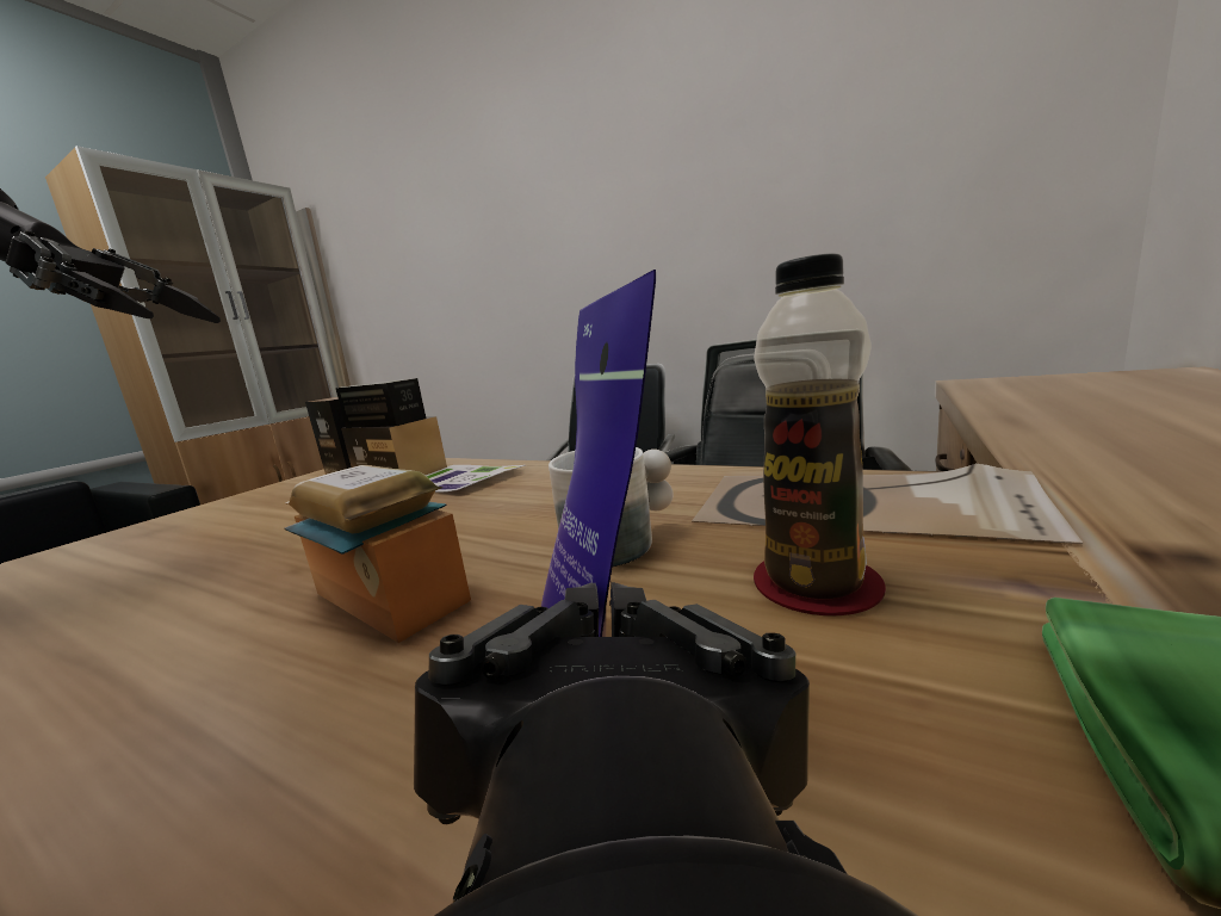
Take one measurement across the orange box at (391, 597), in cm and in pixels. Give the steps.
True size ≈ 8.2 cm
Endpoints: (379, 534), (400, 641)
Size in pixels = √((400 - 379)² + (641 - 534)²) = 109 px
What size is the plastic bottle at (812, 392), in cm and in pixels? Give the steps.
True size ≈ 21.4 cm
Endpoints: (812, 276), (812, 598)
Size in pixels = 598 - 276 = 322 px
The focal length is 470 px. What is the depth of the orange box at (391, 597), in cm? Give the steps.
Depth = focal length × true size / size in pixels = 470 × 8.2 / 109 = 35.4 cm
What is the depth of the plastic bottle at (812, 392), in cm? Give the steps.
Depth = focal length × true size / size in pixels = 470 × 21.4 / 322 = 31.2 cm
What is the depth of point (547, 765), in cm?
6.5
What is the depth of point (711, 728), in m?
0.08
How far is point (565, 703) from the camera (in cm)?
8.0
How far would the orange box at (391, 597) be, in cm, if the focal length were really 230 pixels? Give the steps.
Depth = focal length × true size / size in pixels = 230 × 8.2 / 109 = 17.3 cm
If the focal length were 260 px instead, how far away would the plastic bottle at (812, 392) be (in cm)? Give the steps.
Depth = focal length × true size / size in pixels = 260 × 21.4 / 322 = 17.3 cm
